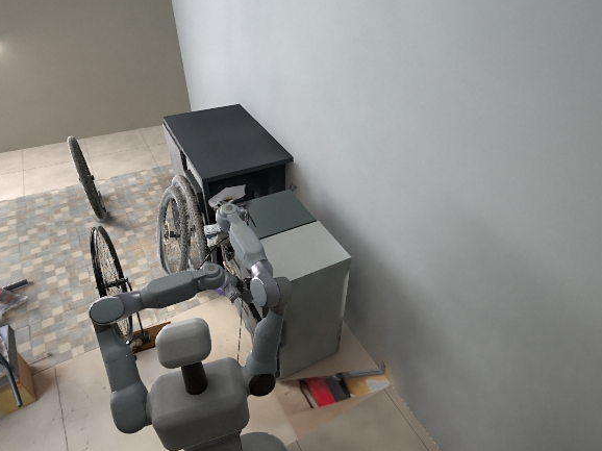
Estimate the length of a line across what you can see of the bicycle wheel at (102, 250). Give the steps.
True span ≈ 32.3 cm
Endpoints: (97, 227), (112, 287)
Apparent span = √((112 − 97)² + (287 − 227)²) = 62 px
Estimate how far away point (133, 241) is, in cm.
294.1
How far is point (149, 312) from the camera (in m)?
2.450
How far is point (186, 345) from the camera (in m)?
1.106
